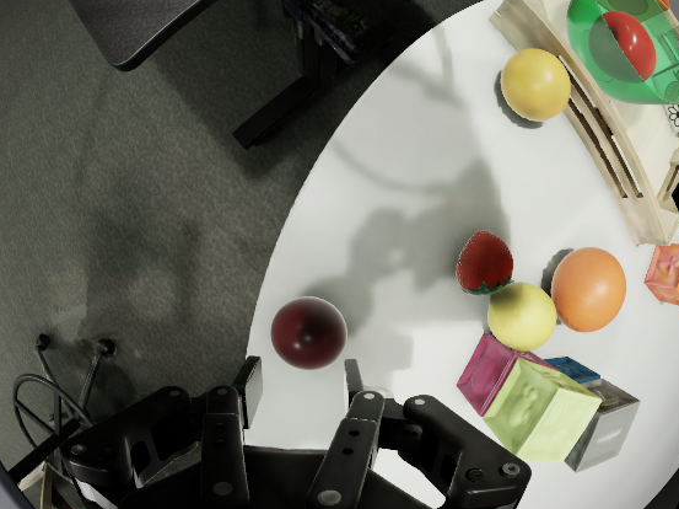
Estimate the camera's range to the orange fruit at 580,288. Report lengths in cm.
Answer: 20.3 cm
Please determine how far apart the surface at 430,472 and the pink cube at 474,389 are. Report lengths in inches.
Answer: 6.4 in
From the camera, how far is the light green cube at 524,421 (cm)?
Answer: 17.1 cm
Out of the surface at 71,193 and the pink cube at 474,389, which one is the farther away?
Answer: The surface at 71,193
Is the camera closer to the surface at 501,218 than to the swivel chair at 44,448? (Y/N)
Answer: Y
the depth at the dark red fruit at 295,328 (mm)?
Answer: 200 mm
